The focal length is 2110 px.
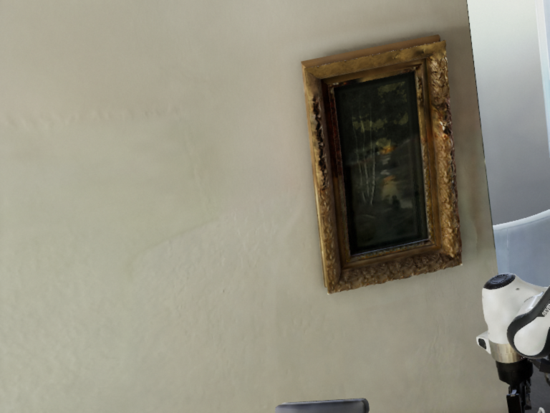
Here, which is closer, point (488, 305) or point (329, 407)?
point (329, 407)

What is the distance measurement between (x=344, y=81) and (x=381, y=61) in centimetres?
8.7

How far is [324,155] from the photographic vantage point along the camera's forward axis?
438.0 cm

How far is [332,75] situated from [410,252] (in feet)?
1.51

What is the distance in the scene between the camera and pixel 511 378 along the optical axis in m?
4.45

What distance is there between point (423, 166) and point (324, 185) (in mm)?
231

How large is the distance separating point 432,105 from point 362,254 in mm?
359

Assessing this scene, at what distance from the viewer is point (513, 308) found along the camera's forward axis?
4372mm

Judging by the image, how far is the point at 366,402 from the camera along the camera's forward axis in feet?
12.46

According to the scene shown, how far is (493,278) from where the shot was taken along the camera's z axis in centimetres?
440.1

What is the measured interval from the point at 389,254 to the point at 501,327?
1.009ft

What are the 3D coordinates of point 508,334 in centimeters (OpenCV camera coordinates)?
(47.7, 26.1, 430.5)

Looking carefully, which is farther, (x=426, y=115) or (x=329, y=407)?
(x=426, y=115)

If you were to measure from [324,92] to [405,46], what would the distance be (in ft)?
0.64

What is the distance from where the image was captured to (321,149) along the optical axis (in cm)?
437.1

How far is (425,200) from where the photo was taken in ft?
14.82

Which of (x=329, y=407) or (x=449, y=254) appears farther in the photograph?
(x=449, y=254)

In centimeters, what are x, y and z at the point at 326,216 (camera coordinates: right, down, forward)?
(10.9, 2.2, 443.3)

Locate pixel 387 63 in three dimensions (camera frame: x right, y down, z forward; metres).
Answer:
(0.231, -0.294, 4.345)

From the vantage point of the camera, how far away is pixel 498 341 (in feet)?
14.46

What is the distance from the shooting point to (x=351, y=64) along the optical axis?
4.32 m
